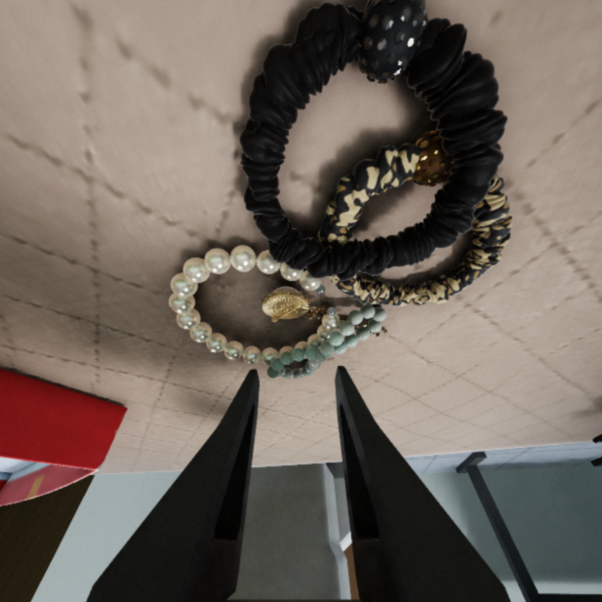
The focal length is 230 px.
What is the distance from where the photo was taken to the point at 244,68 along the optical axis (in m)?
0.050

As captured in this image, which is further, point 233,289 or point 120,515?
point 120,515

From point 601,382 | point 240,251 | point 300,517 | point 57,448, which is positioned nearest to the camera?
point 240,251

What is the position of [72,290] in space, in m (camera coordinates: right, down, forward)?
(-0.092, -0.004, 0.090)

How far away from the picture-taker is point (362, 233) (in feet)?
0.257

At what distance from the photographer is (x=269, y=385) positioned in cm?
14.4

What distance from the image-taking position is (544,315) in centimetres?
10.8

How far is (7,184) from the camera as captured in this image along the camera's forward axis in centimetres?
6.4

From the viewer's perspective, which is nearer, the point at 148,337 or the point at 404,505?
the point at 404,505

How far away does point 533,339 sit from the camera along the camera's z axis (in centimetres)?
11.9

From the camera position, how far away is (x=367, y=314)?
9.5cm

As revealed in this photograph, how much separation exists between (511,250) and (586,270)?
0.037 m

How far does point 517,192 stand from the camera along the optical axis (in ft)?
0.234

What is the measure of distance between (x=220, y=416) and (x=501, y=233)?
189 millimetres

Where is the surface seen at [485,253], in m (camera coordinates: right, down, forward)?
(0.060, -0.015, 0.076)

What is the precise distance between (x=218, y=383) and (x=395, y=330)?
109 millimetres

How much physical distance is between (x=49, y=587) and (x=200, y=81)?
170.1 centimetres
